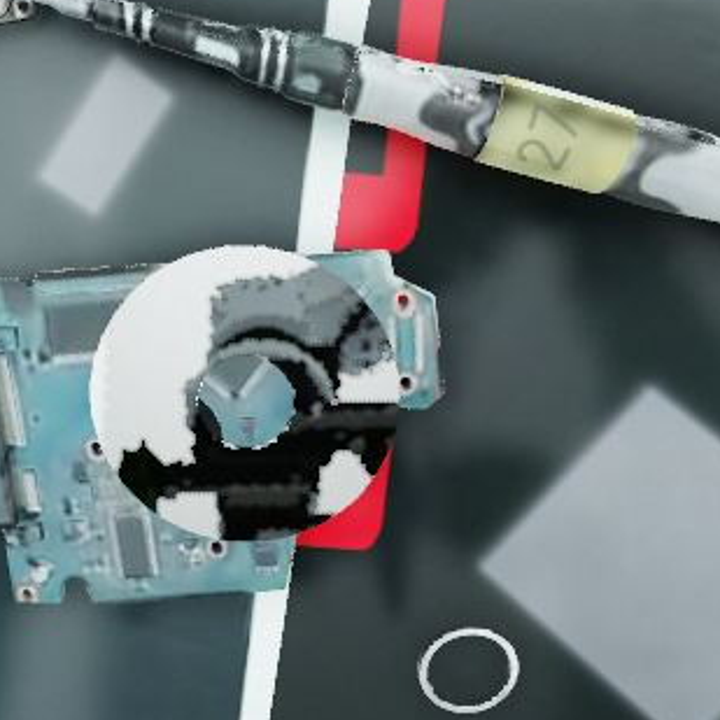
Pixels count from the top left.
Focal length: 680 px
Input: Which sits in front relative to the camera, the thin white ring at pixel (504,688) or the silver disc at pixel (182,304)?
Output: The silver disc is nearer the lens.
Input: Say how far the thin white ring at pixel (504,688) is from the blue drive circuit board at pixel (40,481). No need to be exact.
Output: The distance is about 12 cm.
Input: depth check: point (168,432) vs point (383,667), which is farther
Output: Farther: point (383,667)
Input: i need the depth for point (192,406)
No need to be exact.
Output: Estimated at 14 cm.
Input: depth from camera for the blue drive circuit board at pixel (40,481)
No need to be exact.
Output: I'd say 14 cm.
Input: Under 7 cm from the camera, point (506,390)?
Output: no
